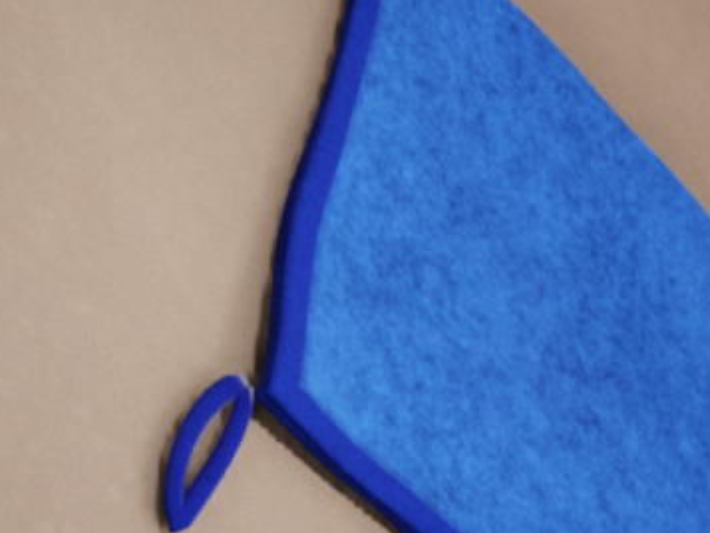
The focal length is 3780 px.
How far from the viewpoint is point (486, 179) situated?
0.783m

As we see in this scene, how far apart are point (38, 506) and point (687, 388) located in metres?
0.208

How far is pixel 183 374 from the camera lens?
689 millimetres

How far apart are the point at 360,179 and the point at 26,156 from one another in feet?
0.298

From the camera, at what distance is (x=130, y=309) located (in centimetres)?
68.5

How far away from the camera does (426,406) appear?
2.403 feet

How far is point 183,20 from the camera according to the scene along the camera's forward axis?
73.1cm

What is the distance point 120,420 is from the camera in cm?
67.0

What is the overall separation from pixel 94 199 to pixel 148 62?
4.0cm

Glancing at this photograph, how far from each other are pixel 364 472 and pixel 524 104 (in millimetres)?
123

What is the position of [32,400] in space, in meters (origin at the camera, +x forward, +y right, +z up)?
(0.654, -0.056, -0.023)

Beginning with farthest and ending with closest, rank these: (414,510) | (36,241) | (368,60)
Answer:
(368,60)
(414,510)
(36,241)

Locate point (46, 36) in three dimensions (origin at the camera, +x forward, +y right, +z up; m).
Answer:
(0.696, -0.057, 0.042)

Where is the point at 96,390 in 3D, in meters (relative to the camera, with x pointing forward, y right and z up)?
(0.668, -0.046, -0.022)

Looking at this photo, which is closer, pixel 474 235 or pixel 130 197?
pixel 130 197

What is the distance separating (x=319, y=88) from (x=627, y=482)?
0.342 ft

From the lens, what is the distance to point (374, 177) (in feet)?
2.462

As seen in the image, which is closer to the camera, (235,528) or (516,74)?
(235,528)

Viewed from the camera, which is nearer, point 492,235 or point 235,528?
point 235,528

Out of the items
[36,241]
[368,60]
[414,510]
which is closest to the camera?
[36,241]

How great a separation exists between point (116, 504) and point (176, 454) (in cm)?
1.7

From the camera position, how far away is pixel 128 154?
70.1 cm

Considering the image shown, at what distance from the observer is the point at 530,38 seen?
0.811 meters
